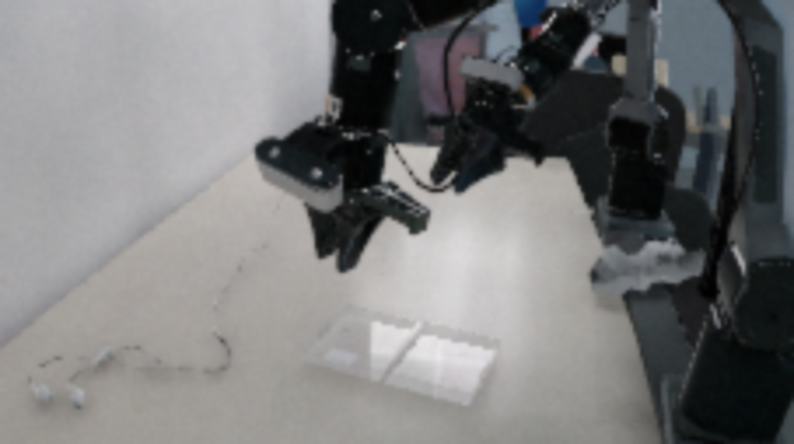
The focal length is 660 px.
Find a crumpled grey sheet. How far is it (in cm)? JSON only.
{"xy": [620, 267], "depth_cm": 85.1}
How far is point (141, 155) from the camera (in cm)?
95.4
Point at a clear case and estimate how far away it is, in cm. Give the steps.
Pixel: (452, 361)
Edges: (318, 330), (485, 372)
Apparent span = √((485 − 318)² + (372 − 330)²) = 172 px
Actual span ≈ 18.8 cm
Depth = focal length × actual span ÷ apparent span = 660 × 18.8 ÷ 172 = 72.1 cm
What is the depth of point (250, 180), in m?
1.246
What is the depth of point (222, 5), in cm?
116.3
